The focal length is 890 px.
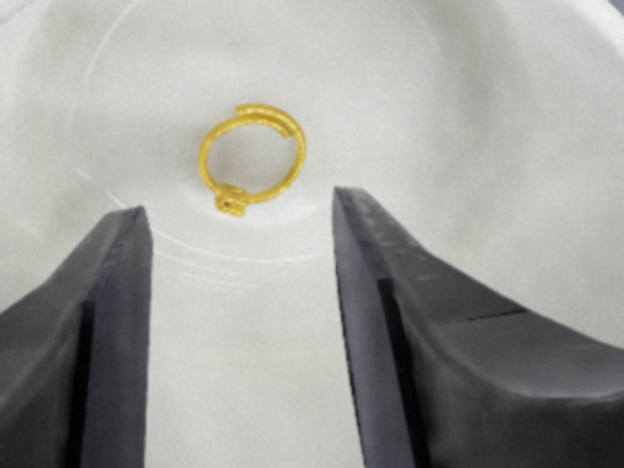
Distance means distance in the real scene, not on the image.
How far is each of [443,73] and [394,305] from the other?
0.082 m

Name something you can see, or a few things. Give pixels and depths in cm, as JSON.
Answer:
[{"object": "gold ring", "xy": [238, 197], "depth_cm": 17.9}]

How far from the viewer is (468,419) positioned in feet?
0.240

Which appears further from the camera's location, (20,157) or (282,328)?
(282,328)

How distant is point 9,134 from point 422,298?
9.0 centimetres

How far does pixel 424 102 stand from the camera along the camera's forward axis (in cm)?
17.5

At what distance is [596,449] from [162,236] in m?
0.148

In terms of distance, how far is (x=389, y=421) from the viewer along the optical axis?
10.4cm

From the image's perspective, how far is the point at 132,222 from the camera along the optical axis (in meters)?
0.135

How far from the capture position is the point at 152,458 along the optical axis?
0.163 m

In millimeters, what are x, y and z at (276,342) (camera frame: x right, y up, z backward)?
(-8, -23, -190)

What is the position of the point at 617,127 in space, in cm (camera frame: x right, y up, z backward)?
(4.3, 1.5, -12.8)

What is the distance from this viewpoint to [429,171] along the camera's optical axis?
18.4 centimetres

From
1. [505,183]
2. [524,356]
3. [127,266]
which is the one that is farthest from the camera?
[505,183]

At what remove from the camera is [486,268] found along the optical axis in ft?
0.573

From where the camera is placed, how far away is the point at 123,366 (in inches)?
4.68

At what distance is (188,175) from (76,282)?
7.4cm

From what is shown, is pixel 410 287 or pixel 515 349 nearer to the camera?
pixel 515 349
